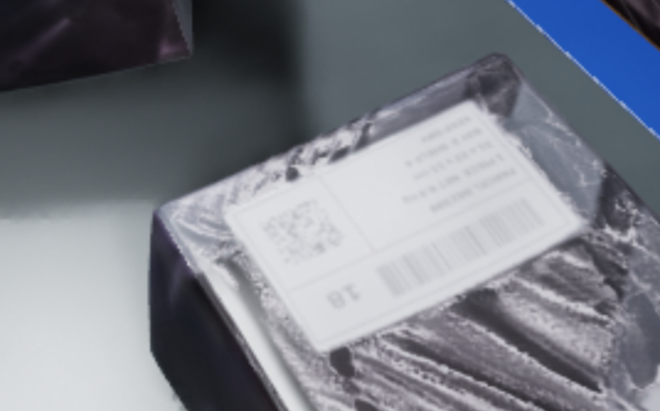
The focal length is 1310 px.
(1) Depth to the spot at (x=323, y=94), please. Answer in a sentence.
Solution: From the viewpoint of this photo, the spot at (x=323, y=94) is 0.883 m away.
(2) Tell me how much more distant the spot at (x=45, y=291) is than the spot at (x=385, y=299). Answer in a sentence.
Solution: The distance from the camera to the spot at (x=45, y=291) minus the distance to the spot at (x=385, y=299) comes out to 0.155 m.
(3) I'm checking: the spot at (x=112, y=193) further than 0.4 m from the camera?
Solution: yes
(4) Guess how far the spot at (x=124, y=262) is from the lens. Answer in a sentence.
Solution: The camera's distance to the spot at (x=124, y=262) comes out to 0.805 m.
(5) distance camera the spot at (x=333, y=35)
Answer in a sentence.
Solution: Looking through the camera, the spot at (x=333, y=35) is about 0.916 m away.
